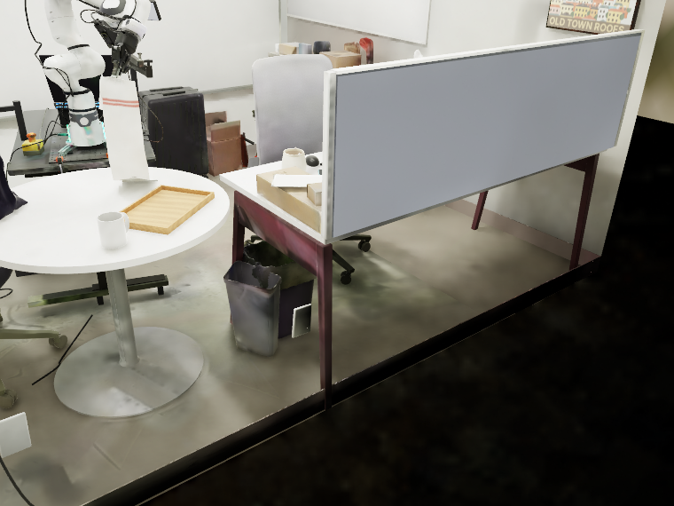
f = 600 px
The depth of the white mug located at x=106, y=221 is 6.4 ft.
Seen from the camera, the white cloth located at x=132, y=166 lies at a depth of 7.6 ft.
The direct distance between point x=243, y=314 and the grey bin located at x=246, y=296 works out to 0.4 ft.
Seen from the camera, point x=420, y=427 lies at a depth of 7.5 ft.
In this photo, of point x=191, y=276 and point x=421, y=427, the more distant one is point x=191, y=276.
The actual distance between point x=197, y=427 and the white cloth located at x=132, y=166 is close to 3.4 ft.
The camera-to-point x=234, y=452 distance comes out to 7.0 ft.
